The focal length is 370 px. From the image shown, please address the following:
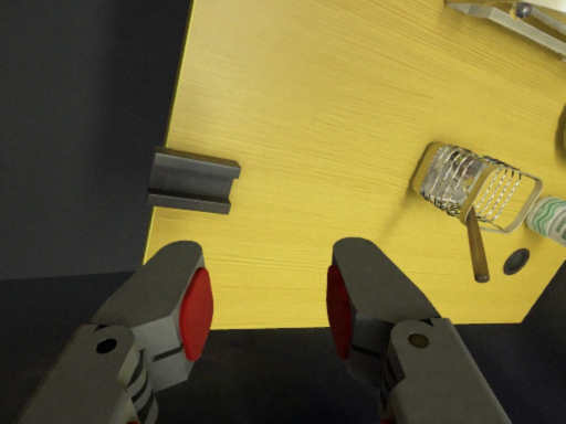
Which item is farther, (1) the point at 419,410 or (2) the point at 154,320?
(2) the point at 154,320

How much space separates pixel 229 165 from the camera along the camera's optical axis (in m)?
0.38

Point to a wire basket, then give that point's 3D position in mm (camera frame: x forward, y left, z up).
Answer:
(433, 161), at (480, -198, 66)

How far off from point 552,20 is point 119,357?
0.55 m

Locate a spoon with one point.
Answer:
[480, 273]

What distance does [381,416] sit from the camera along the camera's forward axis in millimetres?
124

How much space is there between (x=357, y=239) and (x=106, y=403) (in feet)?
0.35

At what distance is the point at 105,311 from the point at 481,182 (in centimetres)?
39.7

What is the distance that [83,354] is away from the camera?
108mm

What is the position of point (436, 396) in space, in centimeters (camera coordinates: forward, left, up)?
(9.3, -3.9, -4.7)

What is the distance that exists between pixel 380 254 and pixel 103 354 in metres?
0.10

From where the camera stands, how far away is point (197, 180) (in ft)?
1.27

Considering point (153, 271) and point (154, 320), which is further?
point (153, 271)

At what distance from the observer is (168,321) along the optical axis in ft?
0.40

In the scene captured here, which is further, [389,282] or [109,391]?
[389,282]

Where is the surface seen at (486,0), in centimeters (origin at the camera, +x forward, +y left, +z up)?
(34.8, -19.4, 20.1)

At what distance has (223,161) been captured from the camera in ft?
1.25

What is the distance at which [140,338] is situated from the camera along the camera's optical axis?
0.12 m

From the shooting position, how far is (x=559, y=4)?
1.025ft
